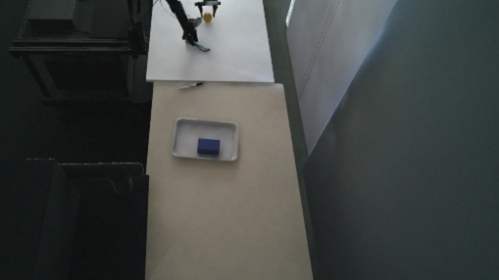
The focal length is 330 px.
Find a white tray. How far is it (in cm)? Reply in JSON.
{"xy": [187, 141], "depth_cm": 172.9}
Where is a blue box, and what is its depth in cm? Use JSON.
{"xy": [208, 149], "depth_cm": 166.0}
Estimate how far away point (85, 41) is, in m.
2.012
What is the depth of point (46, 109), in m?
2.684
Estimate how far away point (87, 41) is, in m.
2.013
